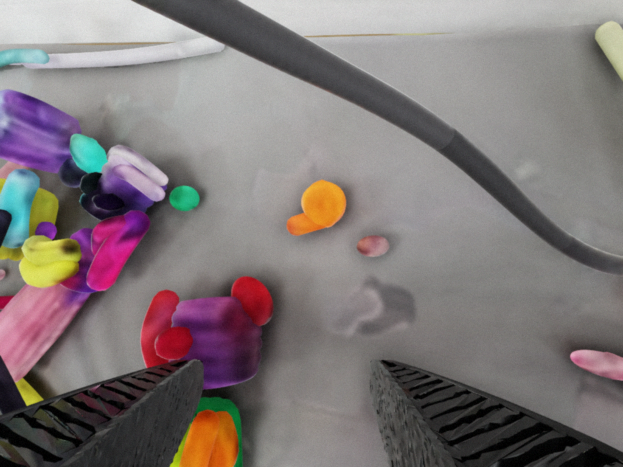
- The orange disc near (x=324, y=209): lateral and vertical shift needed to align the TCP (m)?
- That's 0.011 m to the right and 0.045 m up.
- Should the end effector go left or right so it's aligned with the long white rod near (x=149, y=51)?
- It's left for the long white rod near (x=149, y=51).
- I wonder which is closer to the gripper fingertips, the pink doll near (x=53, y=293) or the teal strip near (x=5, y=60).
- The pink doll sits closer.
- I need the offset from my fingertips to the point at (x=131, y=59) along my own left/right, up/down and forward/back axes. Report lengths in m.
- 0.084 m to the left, 0.118 m up and 0.080 m forward from the fingertips.
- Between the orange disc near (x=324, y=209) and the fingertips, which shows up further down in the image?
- In the image, the fingertips appear further down.
